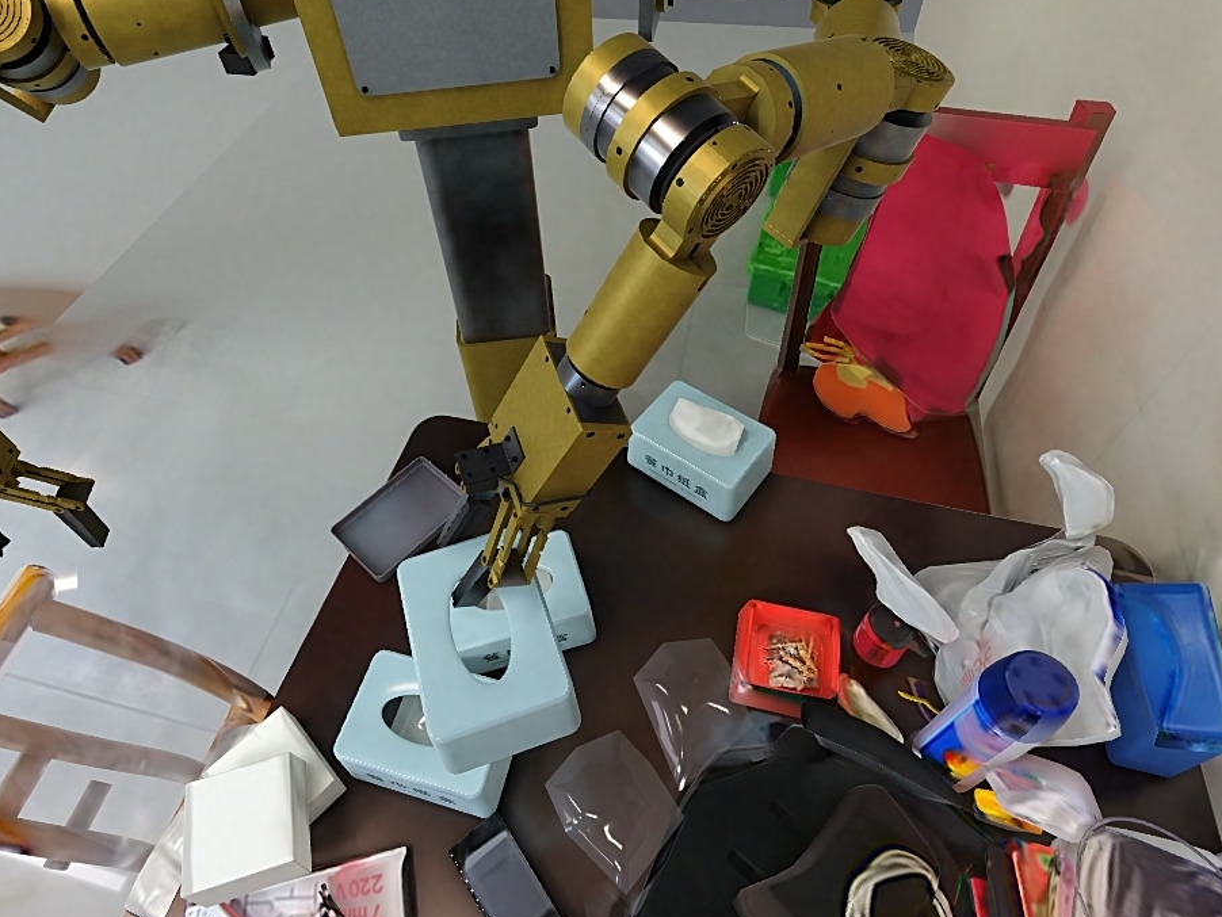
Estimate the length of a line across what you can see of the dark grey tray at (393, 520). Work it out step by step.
Actual size ≈ 15.6 cm
Opposite edges: (354, 557), (446, 476)
Apparent size = √((446 - 354)² + (557 - 476)²) = 123 px
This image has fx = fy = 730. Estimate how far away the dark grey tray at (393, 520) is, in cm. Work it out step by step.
Depth = focal length × actual size / apparent size = 730 × 15.6 / 123 = 92.6 cm
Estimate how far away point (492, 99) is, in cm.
84.8
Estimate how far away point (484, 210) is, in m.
0.98
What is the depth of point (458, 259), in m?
1.04
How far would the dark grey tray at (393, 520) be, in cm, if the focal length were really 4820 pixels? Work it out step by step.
Depth = focal length × actual size / apparent size = 4820 × 15.6 / 123 = 611.3 cm
